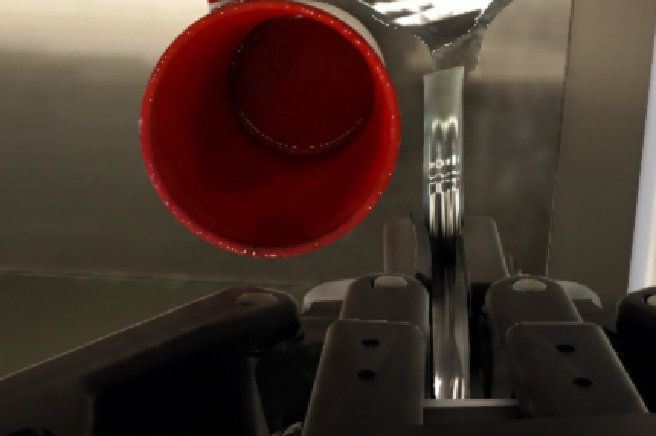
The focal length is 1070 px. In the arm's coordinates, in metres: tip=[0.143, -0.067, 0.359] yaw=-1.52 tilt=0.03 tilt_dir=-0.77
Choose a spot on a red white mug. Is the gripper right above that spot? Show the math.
Red white mug: at (229, 162)
Going straight down, the gripper lands at: (400, 70)
Gap right in the picture ≈ -0.070 m
Gap up in the picture ≈ -0.030 m
Picture right, in the arm's axes = (cos(yaw), sin(yaw)) = (cos(-1.52), sin(-1.52)) = (0.051, -0.999)
Picture up, in the arm's axes = (-sin(yaw), cos(yaw)) = (0.999, 0.051)
Move = gap right · picture right + gap up · picture up = -0.070 · (0.051, -0.999) + (-0.030) · (0.999, 0.051) = (-0.034, 0.068) m
Goal = tip + move = (0.143, -0.067) + (-0.034, 0.068) = (0.109, 0.001) m
Distance to move = √((-0.034)² + 0.068²) = 0.076 m
Lined up (within 0.02 m)? 0.076 ≥ 0.02, so no
